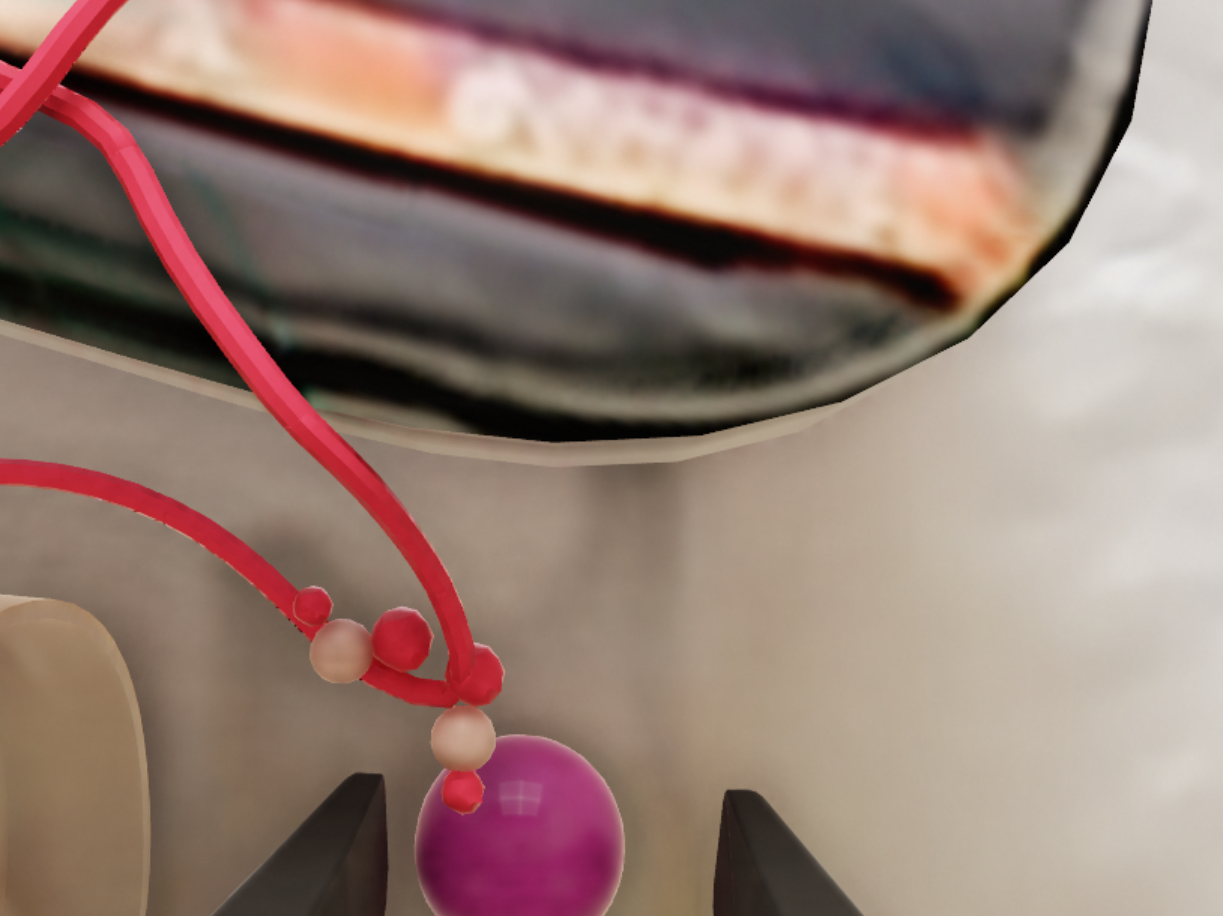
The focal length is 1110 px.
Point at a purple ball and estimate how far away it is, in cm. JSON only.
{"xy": [486, 868], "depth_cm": 9.6}
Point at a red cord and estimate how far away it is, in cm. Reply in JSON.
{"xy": [36, 83], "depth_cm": 6.4}
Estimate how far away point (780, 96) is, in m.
0.074
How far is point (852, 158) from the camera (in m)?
0.074
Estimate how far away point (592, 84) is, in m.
0.073
